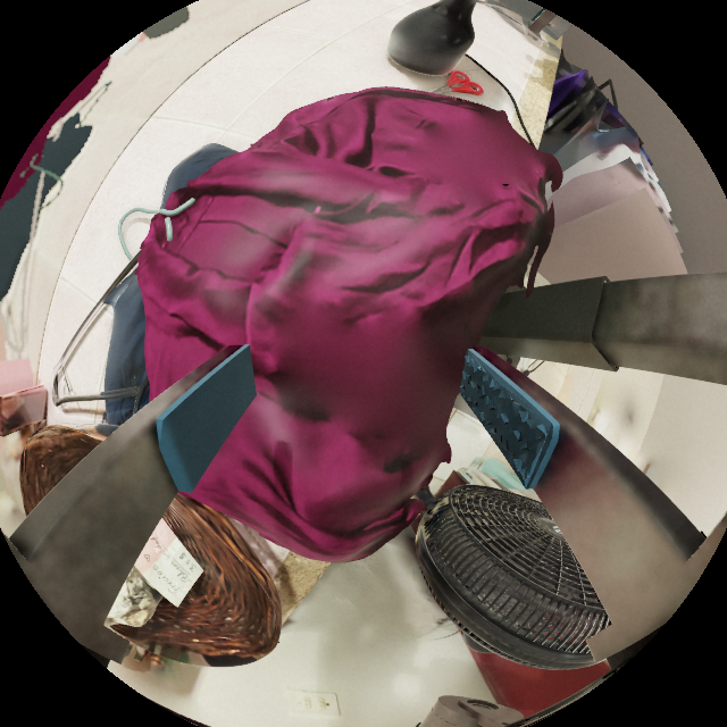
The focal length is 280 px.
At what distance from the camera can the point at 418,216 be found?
20.5 centimetres

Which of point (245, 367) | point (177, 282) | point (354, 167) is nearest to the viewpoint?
point (245, 367)

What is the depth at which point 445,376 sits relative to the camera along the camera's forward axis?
0.832 feet

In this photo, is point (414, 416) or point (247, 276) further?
point (414, 416)

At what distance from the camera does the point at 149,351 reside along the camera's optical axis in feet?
0.585

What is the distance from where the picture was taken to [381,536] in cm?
27.4

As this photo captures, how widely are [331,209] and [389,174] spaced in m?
0.071

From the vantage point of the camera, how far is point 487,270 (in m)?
0.223

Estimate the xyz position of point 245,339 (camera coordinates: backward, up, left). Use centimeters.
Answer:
(-18.0, 1.7, 8.2)

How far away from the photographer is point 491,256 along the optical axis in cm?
21.3

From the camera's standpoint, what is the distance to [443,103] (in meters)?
0.223

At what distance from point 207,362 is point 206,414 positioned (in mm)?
20

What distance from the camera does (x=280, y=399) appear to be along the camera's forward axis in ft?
0.662

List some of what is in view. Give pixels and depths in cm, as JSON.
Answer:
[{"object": "red handled scissors", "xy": [467, 80], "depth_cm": 24.3}, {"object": "pale green hanger", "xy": [123, 243], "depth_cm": 20.5}, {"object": "purple garment", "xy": [349, 433], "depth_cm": 21.6}, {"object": "dark grey hanger", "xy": [135, 390], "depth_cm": 17.6}]

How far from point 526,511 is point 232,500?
47.4cm

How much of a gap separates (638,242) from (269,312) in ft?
3.598

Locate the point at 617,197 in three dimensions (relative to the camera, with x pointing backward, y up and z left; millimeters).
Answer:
(-479, 521, -794)

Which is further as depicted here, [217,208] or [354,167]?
[354,167]
